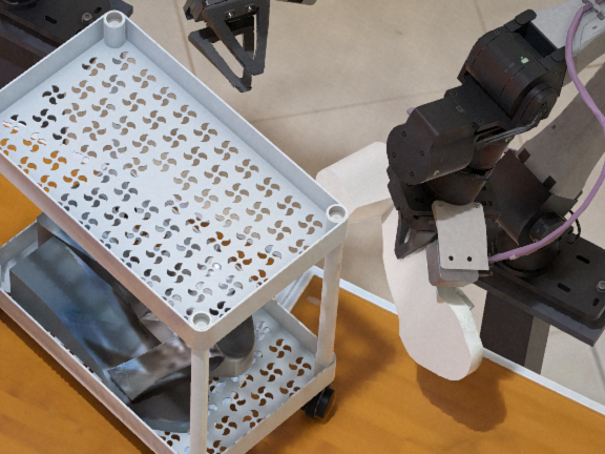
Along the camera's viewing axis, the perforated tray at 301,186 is 2.97 m out.
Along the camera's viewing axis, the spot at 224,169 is 2.98 m out.
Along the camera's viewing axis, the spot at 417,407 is 3.20 m out.
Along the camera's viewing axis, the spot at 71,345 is 3.15 m out.
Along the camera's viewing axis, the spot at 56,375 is 3.20 m out.
